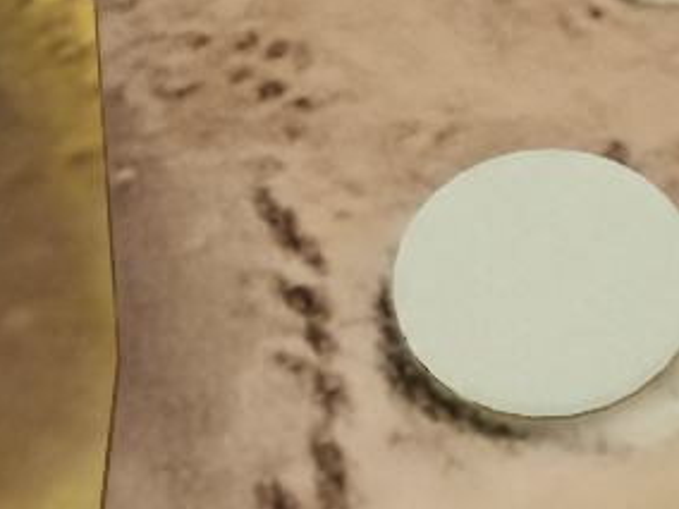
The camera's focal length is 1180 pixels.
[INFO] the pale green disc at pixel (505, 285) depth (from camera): 5.4 inches
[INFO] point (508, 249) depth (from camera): 5.4 inches
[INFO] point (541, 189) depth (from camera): 5.6 inches
